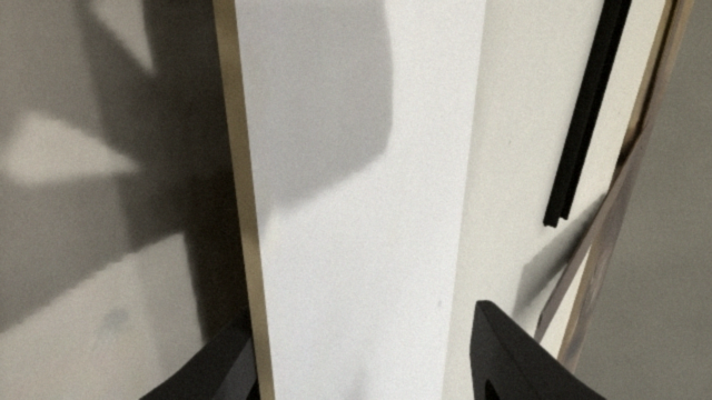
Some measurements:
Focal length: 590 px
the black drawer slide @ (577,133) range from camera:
32.2 cm
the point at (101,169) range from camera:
10.0 cm
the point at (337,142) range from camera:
10.2 cm
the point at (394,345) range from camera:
17.3 cm
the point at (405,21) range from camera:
12.2 cm
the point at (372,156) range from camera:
12.0 cm
